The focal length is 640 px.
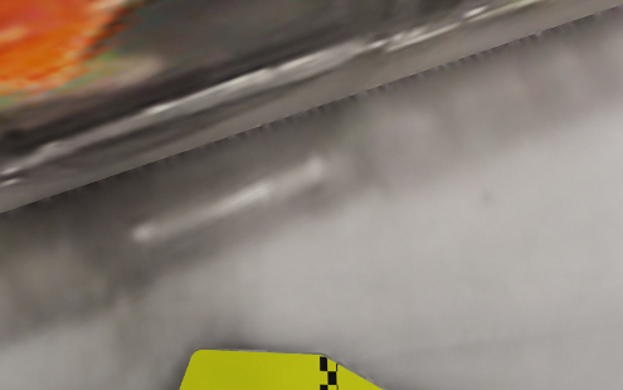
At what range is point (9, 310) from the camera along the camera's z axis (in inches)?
4.71

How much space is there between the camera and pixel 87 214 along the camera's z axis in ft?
0.404

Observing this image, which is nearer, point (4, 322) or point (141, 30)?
point (141, 30)

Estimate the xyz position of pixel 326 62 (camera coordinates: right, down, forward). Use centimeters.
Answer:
(0.2, -2.2, 10.6)

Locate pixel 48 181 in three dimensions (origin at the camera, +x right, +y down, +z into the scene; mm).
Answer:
(-47, -2, 115)

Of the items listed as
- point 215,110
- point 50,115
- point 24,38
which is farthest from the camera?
point 215,110

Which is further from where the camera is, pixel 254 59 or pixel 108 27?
pixel 254 59

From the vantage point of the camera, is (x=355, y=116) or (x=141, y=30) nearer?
(x=141, y=30)

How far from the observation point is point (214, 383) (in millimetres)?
110

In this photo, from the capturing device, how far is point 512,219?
0.123 metres

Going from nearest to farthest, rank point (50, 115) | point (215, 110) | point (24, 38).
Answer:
1. point (24, 38)
2. point (50, 115)
3. point (215, 110)

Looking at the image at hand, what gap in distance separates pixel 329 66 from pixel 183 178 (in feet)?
0.123

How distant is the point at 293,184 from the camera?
12.4 cm

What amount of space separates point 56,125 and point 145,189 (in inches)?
1.30

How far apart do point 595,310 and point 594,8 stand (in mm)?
59

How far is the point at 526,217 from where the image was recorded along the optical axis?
12.3cm

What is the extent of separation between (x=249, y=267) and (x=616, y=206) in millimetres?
71

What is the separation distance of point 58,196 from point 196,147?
0.028m

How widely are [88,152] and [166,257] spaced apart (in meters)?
0.026

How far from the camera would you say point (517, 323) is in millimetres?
120

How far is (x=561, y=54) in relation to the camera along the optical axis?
13.0cm

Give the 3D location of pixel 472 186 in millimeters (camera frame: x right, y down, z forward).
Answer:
(31, -2, 125)

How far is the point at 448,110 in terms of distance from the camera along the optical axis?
0.127 metres
